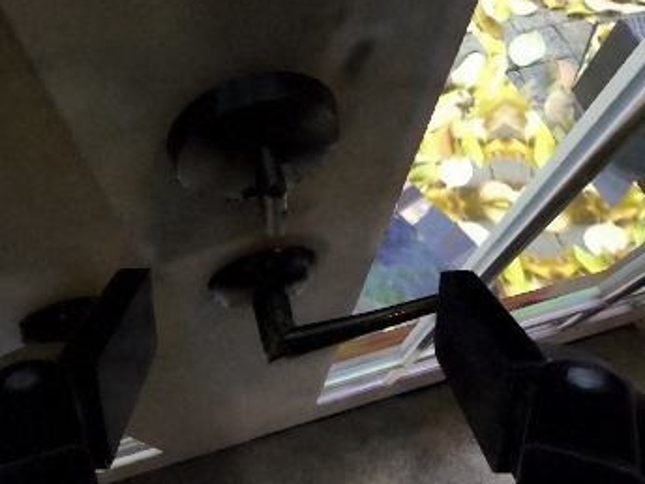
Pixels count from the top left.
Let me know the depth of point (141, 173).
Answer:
20.3 centimeters
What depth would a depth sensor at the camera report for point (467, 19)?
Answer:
18.6 centimeters
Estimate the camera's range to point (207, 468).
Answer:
110.7 centimeters
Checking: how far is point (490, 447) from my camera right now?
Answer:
9.6 centimeters
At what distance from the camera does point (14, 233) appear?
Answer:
21.3 centimeters
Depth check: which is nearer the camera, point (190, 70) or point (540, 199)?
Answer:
point (190, 70)
